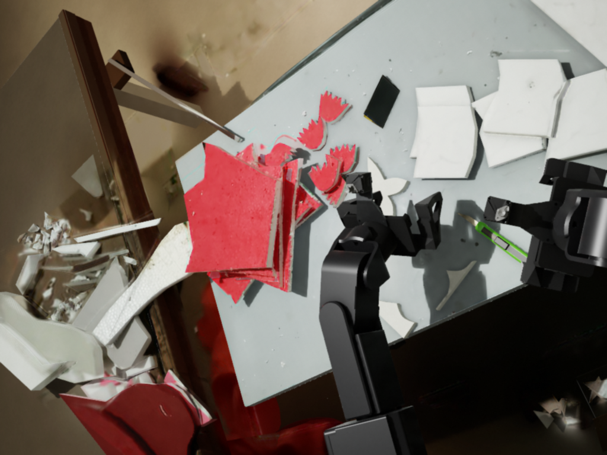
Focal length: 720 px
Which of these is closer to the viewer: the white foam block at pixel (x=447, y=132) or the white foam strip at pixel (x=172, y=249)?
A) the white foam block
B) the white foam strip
A
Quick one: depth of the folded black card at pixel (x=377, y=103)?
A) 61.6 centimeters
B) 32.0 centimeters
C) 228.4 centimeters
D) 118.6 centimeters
D
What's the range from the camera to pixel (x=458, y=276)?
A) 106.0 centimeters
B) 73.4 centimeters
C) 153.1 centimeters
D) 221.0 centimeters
A
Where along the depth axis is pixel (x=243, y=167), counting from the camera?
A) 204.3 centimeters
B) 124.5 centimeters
B
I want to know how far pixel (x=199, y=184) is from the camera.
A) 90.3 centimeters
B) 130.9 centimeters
B
